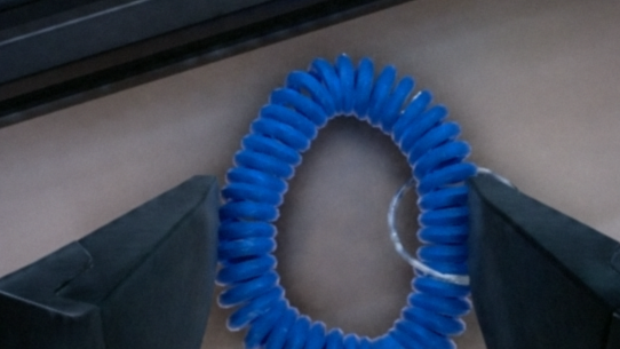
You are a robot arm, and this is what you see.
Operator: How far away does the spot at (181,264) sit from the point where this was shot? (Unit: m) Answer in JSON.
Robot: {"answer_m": 0.091}
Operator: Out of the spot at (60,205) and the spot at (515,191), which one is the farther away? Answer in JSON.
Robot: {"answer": "spot at (60,205)"}
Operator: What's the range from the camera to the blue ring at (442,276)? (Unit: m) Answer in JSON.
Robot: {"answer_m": 0.111}
